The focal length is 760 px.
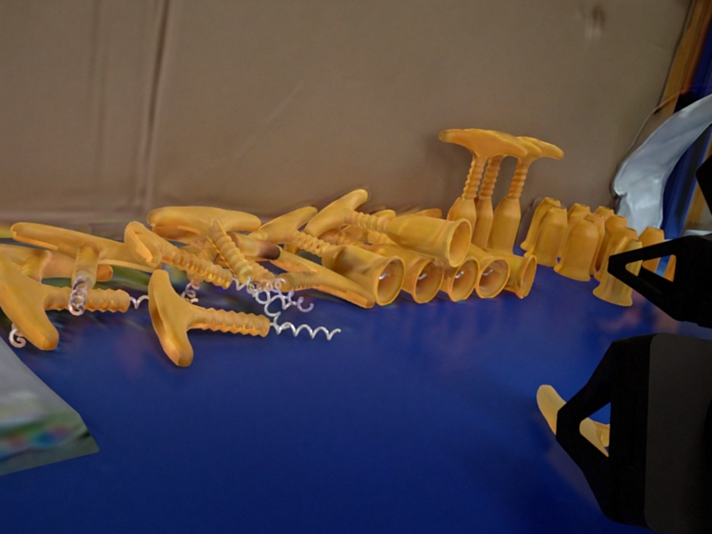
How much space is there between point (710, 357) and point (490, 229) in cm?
46.1

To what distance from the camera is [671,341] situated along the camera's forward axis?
10.13 inches

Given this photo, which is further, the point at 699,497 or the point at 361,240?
the point at 361,240

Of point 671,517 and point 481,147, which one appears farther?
point 481,147

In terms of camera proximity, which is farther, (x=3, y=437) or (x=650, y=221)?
(x=650, y=221)

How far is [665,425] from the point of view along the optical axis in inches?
9.89

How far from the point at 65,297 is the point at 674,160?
73.6 centimetres

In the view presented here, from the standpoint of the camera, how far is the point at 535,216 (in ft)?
2.490

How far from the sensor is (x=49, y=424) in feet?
0.917

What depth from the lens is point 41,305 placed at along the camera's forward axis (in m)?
0.348

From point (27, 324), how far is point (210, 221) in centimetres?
15.1

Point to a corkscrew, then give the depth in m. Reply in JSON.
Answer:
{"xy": [148, 247], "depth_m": 0.386}

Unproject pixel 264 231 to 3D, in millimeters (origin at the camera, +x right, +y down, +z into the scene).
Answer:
(-66, -26, 545)

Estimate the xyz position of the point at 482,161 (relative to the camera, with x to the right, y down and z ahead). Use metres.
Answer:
(0.106, -0.088, 0.637)

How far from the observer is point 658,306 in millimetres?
608

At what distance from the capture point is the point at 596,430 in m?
0.368

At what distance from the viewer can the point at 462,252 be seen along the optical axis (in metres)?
0.543

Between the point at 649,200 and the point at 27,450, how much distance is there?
777 millimetres
